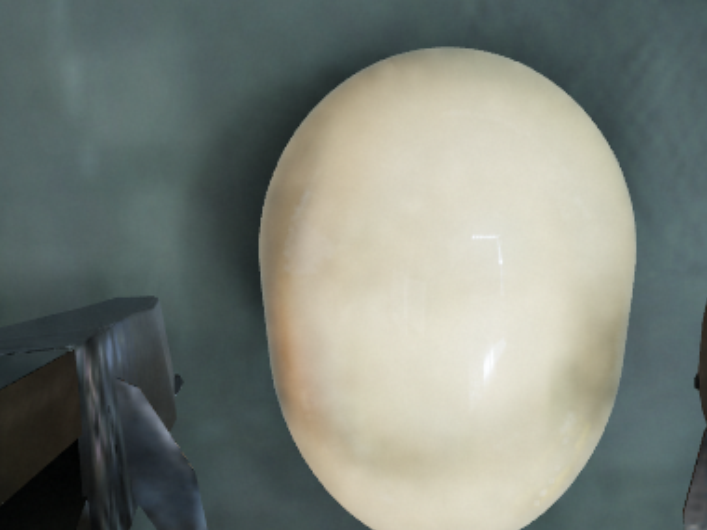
range to the point at x=205, y=95 (m): 0.139
the point at x=205, y=95 → the point at x=588, y=270 length (m): 0.060
the point at x=536, y=51/the point at x=276, y=216 closer to camera: point at x=276, y=216
the point at x=220, y=140 camera distance (m): 0.140
